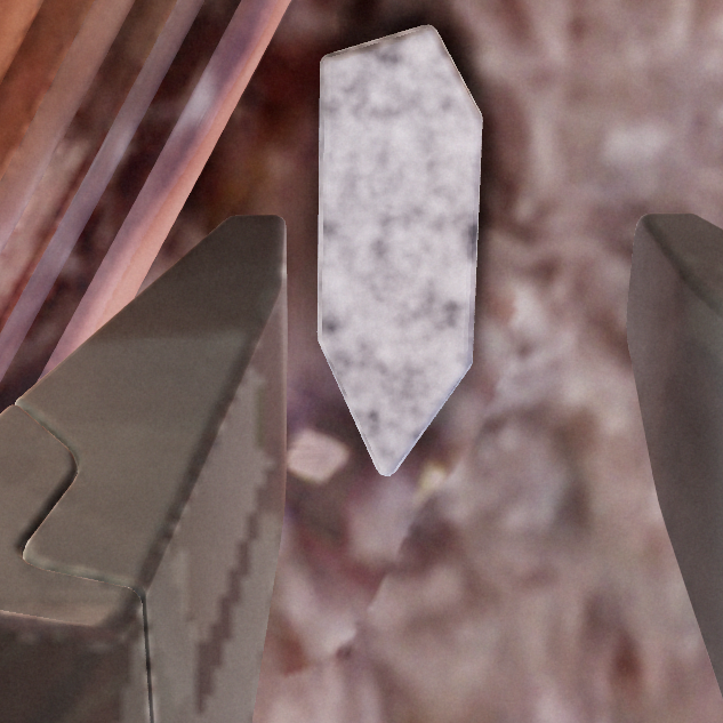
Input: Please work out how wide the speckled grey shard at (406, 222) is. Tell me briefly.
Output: 0.5 inches
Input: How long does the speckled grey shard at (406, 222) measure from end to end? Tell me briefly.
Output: 1.5 inches end to end.
